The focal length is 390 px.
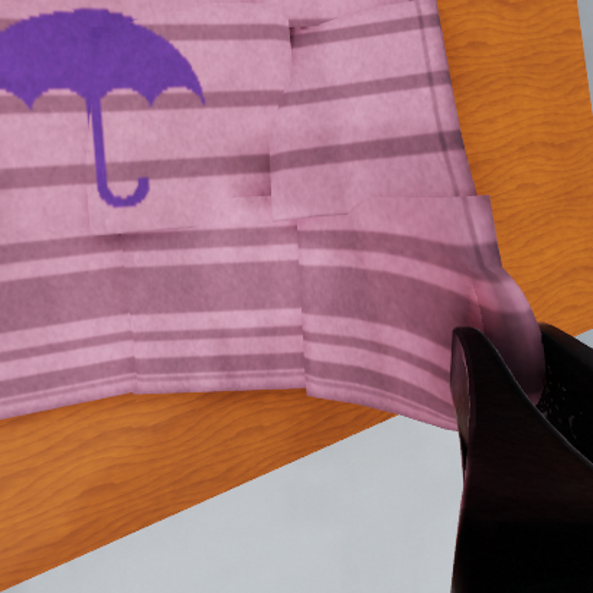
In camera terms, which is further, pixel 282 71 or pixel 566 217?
pixel 566 217

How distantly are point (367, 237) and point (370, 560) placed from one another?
33.2cm

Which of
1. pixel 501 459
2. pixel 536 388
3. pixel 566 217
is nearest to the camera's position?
pixel 501 459

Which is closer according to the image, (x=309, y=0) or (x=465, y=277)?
(x=465, y=277)

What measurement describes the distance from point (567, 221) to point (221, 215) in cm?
19.7

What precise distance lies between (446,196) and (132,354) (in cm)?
14.0

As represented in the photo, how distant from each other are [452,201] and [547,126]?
13.6 cm

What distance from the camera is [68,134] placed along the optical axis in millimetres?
147

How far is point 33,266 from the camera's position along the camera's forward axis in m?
0.16

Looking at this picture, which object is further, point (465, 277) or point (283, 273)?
point (283, 273)

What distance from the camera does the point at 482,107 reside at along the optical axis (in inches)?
7.04

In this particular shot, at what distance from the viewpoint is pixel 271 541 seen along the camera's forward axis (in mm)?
349

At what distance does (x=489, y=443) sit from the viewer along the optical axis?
0.211 ft

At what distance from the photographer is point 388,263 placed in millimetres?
132

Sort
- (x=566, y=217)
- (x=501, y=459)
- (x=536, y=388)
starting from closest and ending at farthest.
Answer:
(x=501, y=459)
(x=536, y=388)
(x=566, y=217)

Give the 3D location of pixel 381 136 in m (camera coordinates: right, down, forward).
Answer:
(0.032, -0.061, 0.132)

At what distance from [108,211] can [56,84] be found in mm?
49

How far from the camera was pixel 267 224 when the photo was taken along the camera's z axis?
151mm

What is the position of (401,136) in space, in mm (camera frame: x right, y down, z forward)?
(39, -60, 130)

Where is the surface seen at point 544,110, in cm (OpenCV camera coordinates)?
(14.1, -10.6, 18.4)

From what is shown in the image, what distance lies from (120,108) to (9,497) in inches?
6.35

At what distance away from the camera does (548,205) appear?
201 mm

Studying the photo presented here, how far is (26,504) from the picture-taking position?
200 mm
